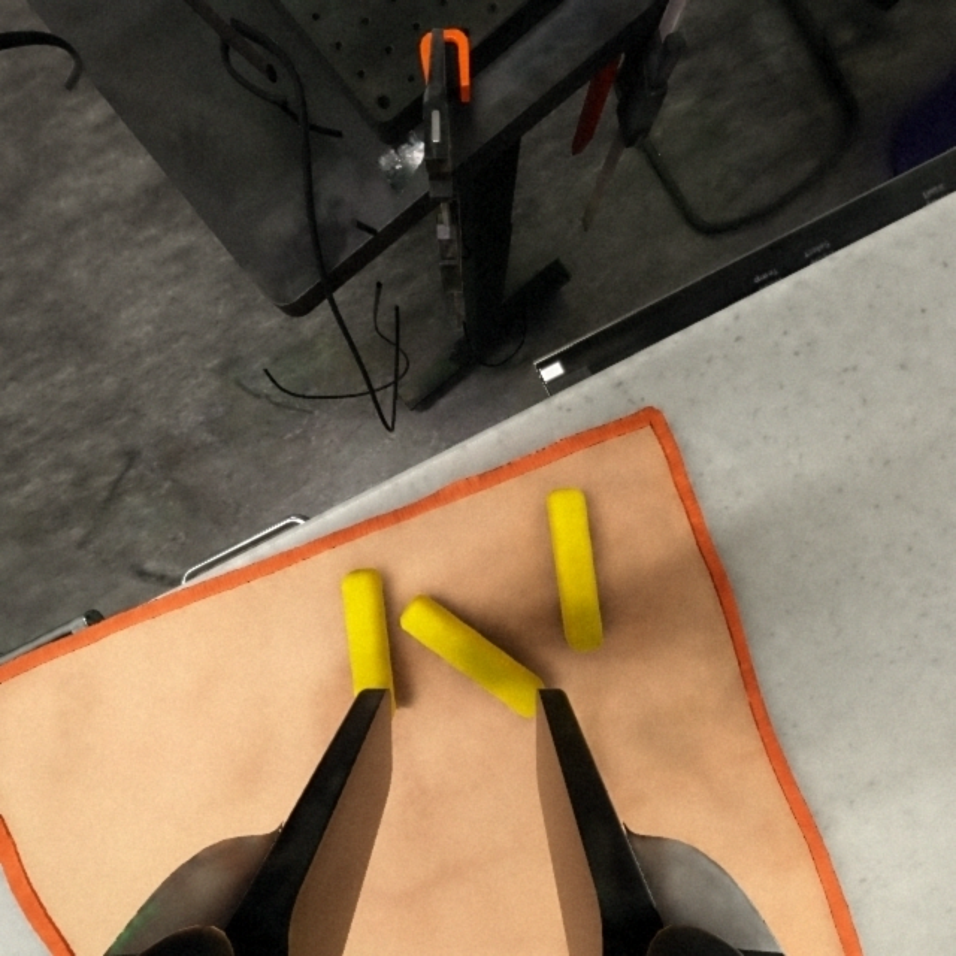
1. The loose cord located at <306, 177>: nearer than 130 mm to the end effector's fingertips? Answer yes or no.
No
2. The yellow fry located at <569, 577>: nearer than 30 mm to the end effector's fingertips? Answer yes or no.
No
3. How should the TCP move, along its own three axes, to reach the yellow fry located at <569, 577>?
Right by 32 mm, up by 27 mm, forward by 26 mm
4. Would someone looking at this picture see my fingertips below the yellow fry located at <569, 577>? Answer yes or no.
Yes
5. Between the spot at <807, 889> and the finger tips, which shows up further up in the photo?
The finger tips
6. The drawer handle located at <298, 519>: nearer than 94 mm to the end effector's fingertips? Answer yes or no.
No
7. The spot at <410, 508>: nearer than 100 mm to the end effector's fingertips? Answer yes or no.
Yes
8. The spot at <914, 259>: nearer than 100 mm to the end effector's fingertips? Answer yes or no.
No
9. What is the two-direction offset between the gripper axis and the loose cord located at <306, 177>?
Left by 105 mm, up by 252 mm
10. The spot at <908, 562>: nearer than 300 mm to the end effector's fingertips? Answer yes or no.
Yes
